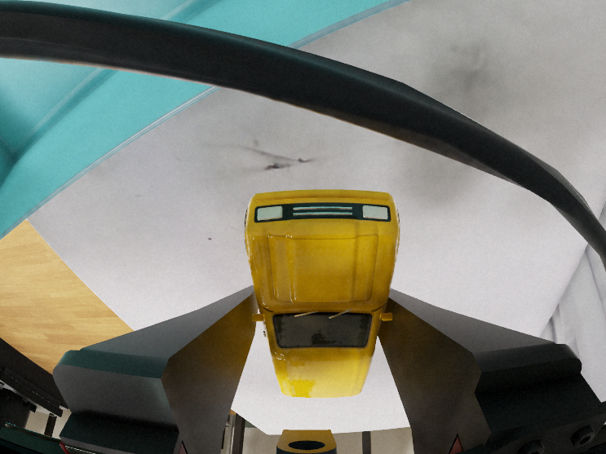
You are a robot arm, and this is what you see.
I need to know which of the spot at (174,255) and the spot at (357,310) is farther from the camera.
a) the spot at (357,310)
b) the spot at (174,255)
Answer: b
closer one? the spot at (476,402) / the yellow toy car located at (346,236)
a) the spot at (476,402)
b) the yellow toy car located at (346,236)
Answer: a
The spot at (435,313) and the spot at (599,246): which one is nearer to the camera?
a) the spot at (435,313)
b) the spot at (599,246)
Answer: b
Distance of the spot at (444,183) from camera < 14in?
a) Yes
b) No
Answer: a
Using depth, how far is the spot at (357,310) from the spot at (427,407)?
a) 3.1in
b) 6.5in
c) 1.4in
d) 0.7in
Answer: c
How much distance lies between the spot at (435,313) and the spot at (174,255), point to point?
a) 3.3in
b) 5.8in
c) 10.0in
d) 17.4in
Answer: c
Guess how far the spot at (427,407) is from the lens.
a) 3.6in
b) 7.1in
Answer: a
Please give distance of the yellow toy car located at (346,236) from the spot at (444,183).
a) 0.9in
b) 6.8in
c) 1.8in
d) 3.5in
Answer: b
